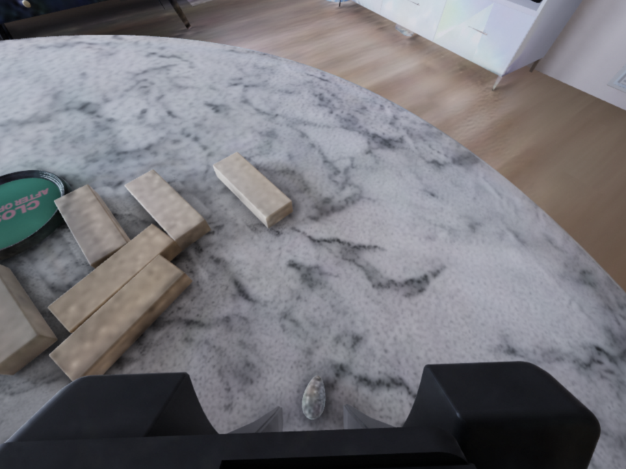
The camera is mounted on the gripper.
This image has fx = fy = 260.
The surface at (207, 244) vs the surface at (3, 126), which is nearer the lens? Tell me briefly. The surface at (207, 244) is closest.
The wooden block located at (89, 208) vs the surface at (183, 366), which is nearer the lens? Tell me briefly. The surface at (183, 366) is closest.
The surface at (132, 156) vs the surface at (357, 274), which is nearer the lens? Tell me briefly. The surface at (357, 274) is closest.
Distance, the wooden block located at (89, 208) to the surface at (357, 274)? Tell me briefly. Around 8.1 inches, point to point.
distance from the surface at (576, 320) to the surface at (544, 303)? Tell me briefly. Around 0.8 inches, point to point.
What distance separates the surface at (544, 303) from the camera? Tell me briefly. Maybe 7.1 inches.
